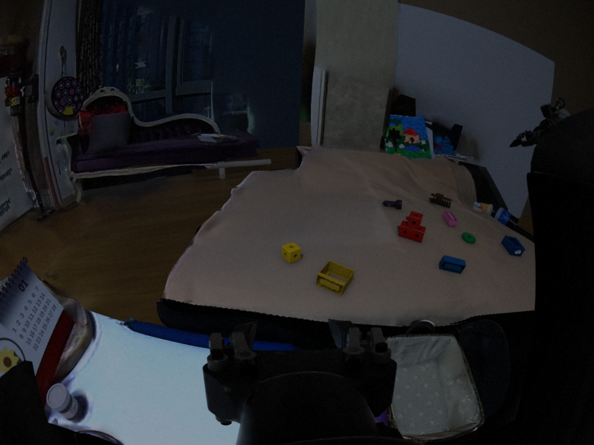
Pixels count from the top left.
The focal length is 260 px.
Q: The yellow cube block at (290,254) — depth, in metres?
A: Approximately 0.61 m.
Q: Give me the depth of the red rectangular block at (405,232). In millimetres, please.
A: Its depth is about 681 mm.
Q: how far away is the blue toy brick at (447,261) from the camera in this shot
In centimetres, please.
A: Maybe 56 cm.
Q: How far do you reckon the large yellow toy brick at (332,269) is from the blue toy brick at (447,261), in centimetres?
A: Close to 28 cm.
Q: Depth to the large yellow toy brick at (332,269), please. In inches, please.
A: Maybe 24 in.
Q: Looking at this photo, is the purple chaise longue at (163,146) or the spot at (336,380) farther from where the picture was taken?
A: My answer is the purple chaise longue at (163,146).
